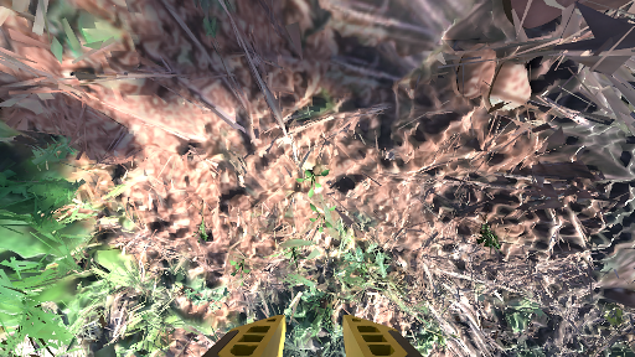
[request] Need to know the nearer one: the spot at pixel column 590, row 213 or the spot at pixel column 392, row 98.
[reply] the spot at pixel column 392, row 98
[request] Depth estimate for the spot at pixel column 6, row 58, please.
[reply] 12.4 cm
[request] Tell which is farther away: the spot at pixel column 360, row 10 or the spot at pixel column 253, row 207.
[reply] the spot at pixel column 253, row 207
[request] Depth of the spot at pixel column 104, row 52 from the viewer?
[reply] 18.3 cm
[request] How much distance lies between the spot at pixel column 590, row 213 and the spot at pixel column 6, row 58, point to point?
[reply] 52.8 cm
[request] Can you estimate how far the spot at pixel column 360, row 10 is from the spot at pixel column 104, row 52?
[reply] 22.1 cm
